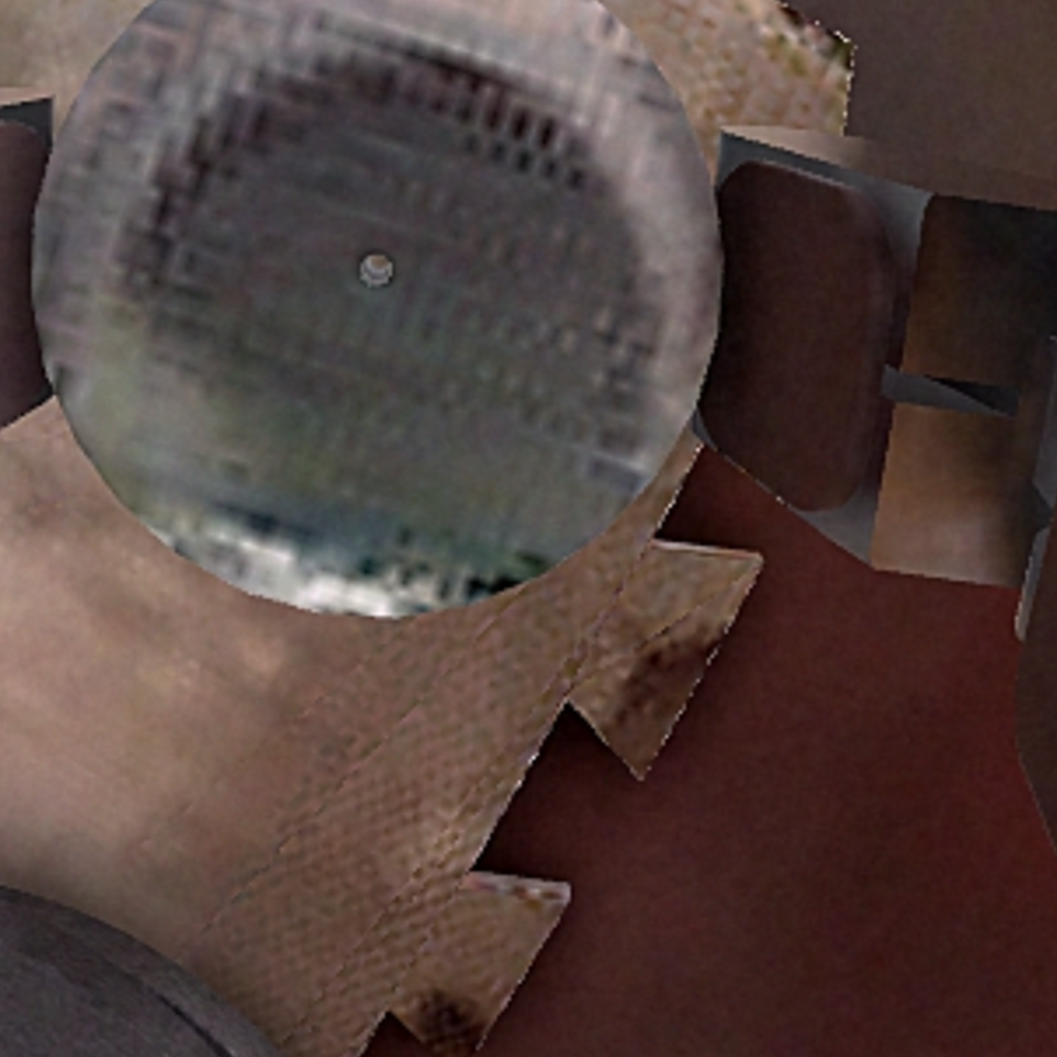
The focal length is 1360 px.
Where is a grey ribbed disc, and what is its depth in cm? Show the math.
Position in the image: (519, 141)
Edge pixels: (32, 267), (720, 267)
Span in the image = 720 - 32 = 688 px
Physical span ≈ 6.6 cm
Depth = focal length * physical span / span in the image = 1360 * 6.6 / 688 = 13.0 cm
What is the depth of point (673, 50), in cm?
20.0
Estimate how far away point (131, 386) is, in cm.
12.9
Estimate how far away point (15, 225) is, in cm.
12.8
